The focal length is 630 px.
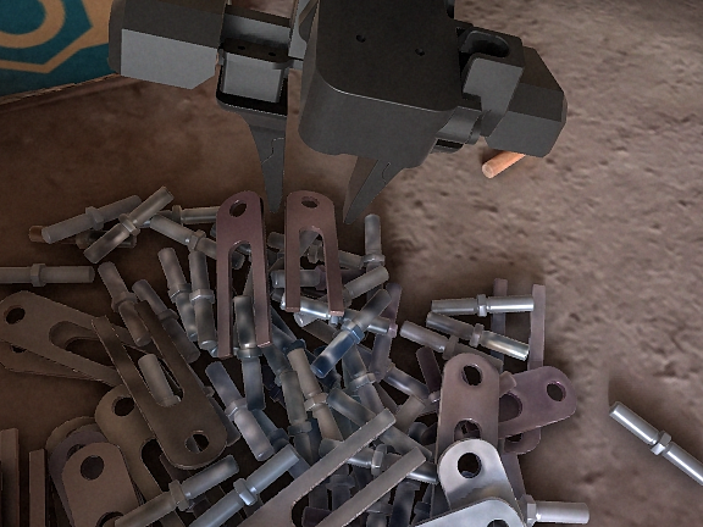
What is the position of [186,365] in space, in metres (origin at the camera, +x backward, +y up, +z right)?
(-0.284, -0.046, -0.074)

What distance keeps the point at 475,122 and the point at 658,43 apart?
28.9cm

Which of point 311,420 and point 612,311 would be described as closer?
point 311,420

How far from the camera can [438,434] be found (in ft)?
0.877

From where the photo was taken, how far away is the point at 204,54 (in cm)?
23.4

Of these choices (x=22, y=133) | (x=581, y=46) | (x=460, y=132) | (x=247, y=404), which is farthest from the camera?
(x=581, y=46)

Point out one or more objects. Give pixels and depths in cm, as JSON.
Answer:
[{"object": "forked plate", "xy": [326, 225], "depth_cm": 32.3}, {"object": "orange cylindrical rod", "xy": [502, 157], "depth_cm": 35.7}, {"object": "stud", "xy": [43, 275], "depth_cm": 31.1}]

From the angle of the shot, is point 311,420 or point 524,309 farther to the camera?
point 524,309

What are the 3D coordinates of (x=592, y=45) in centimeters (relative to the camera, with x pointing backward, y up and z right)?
(-41.6, 14.5, 16.1)

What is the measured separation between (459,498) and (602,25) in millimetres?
338

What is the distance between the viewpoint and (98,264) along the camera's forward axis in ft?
1.067

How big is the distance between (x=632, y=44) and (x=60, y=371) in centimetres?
39.9

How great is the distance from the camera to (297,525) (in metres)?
0.272

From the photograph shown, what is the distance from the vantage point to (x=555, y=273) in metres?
0.335

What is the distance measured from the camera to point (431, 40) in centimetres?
20.9

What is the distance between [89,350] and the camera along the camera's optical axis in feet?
0.997

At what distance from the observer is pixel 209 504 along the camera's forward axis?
0.265 m

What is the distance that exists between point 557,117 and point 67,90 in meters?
0.281
